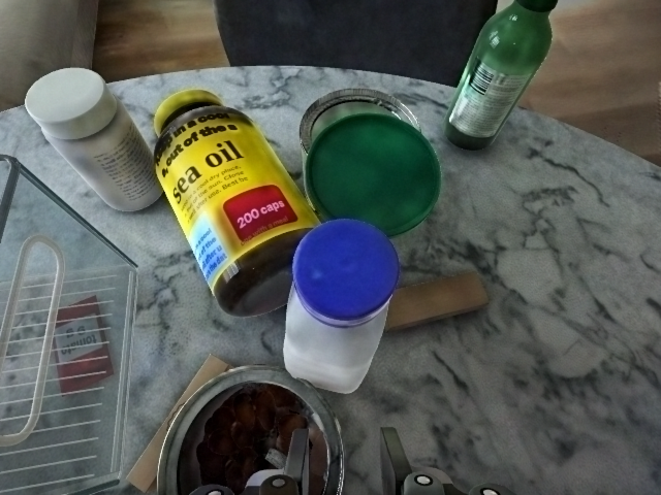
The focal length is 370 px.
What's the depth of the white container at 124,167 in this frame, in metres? Approx. 0.254 m
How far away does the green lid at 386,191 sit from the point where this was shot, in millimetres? Approx. 230 mm
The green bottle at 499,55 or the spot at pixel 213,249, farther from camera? The green bottle at 499,55
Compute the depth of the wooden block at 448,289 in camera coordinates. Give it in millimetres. Approx. 258 mm
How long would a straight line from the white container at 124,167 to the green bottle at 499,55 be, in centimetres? Approx. 26.9 cm
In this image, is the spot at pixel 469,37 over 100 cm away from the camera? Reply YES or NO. NO
